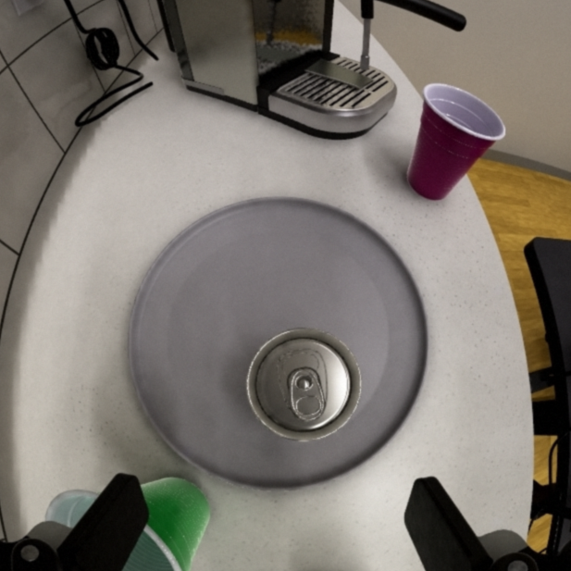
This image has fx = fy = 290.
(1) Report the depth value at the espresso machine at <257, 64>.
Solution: 291 millimetres
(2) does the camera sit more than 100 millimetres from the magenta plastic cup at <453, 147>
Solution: yes
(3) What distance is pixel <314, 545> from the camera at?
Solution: 171 millimetres
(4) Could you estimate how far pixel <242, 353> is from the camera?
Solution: 232 millimetres
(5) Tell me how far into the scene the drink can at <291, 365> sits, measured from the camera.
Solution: 131 millimetres
